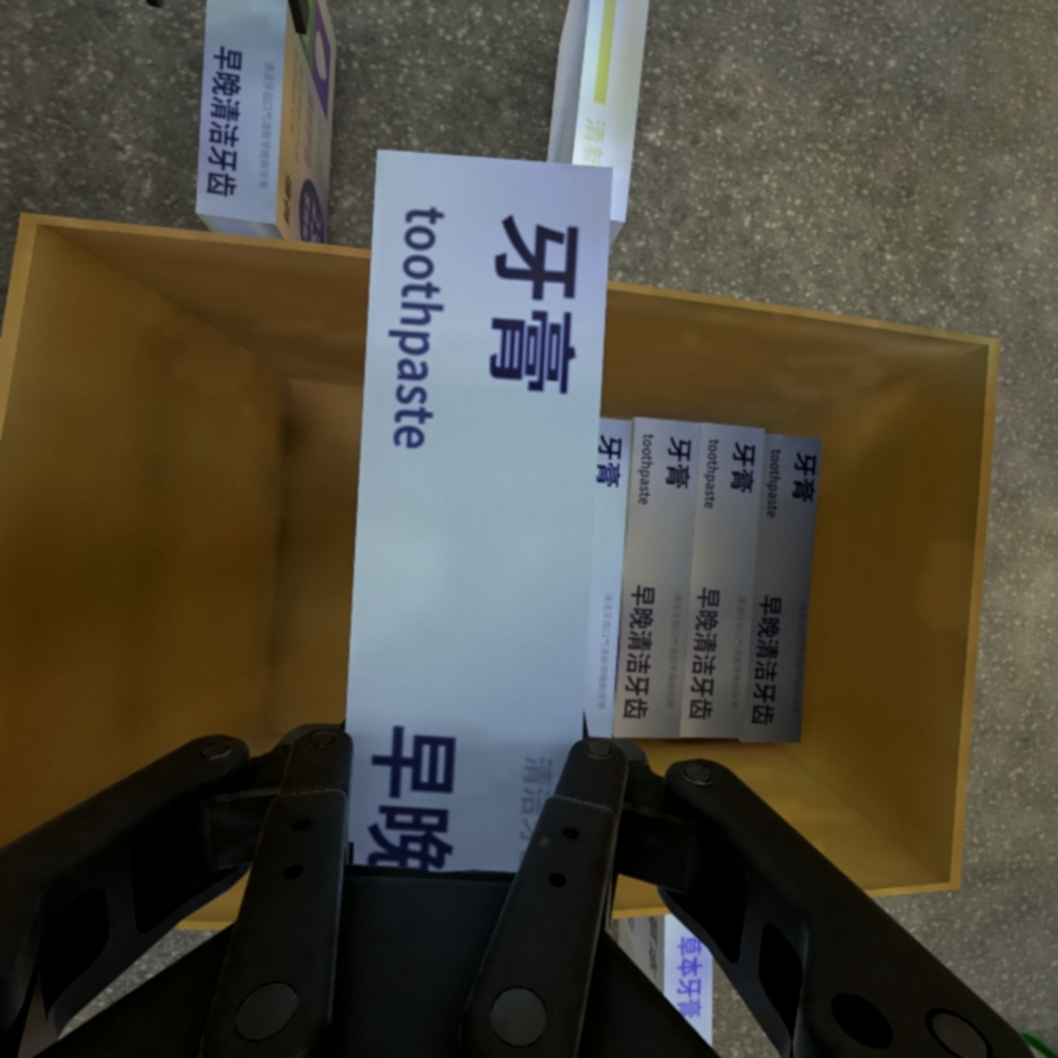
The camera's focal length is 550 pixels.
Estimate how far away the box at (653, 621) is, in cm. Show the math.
Actual span ≈ 22.7 cm
Opposite edges: (647, 736), (664, 420)
Span in the image = √((664 - 647)² + (736 - 420)²) = 316 px
Distance = focal length · actual span / span in the image = 550 · 22.7 / 316 = 39.5 cm
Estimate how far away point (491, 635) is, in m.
0.115
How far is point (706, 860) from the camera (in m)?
0.102
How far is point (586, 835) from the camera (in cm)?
8.1
